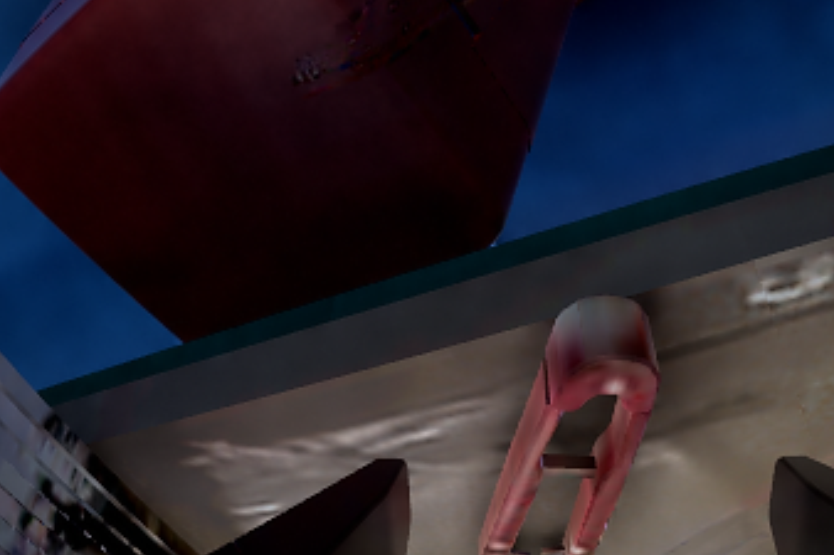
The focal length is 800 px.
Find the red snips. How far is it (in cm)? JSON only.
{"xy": [593, 356], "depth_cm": 11.2}
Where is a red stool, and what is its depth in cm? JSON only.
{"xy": [255, 112], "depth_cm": 42.7}
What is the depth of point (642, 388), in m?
0.12
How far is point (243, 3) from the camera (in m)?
0.38
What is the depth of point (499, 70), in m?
0.55
